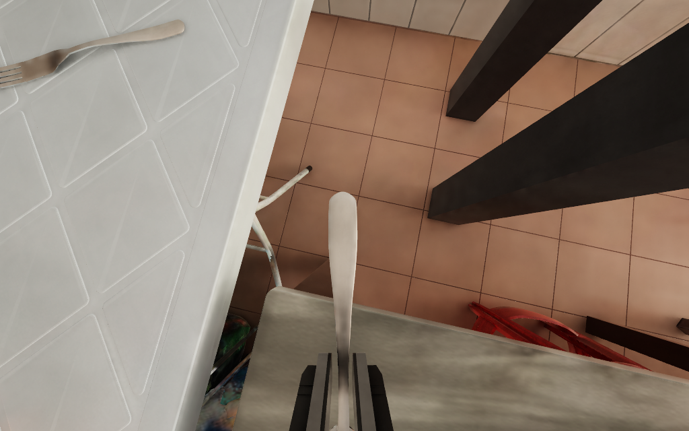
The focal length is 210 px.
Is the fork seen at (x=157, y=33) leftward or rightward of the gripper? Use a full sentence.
In the photo, the fork seen at (x=157, y=33) is found to the left of the gripper.
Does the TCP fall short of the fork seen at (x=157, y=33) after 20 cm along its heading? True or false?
False
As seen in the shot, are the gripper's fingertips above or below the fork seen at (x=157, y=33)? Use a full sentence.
In the shot, the gripper's fingertips are below the fork seen at (x=157, y=33).
